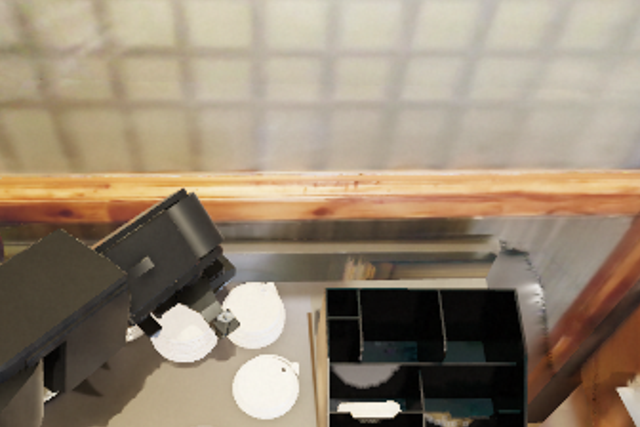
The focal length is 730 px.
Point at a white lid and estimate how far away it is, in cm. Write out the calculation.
Position in the image: (261, 391)
Opposite edges: (232, 386), (298, 386)
Size in pixels = 298 - 232 = 66 px
True size: about 9.1 cm
Distance from the camera = focal length * true size / size in pixels = 730 * 9.1 / 66 = 100.7 cm
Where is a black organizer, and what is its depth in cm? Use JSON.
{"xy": [482, 359], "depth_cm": 106.5}
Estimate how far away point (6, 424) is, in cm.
53.7
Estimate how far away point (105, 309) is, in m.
0.597
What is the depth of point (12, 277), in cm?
57.6
